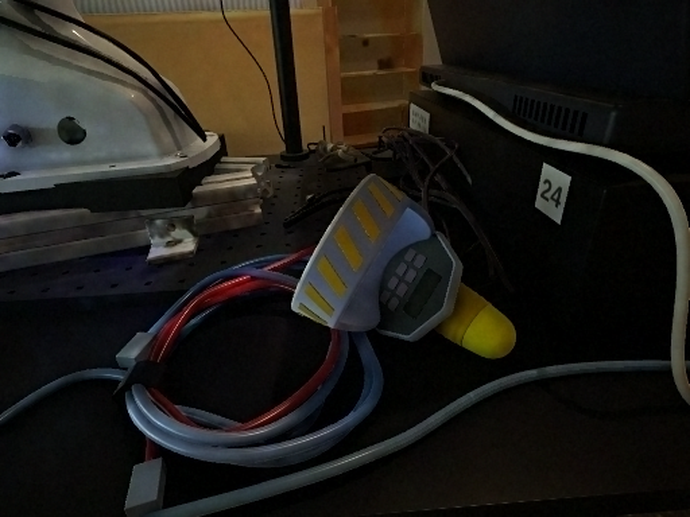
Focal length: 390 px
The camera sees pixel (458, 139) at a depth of 37.6 centimeters.
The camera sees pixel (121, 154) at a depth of 33.1 centimeters.
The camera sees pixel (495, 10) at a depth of 32.7 centimeters.
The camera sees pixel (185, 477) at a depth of 17.2 centimeters.
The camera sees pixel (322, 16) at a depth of 133.0 centimeters.
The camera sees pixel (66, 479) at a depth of 17.4 centimeters.
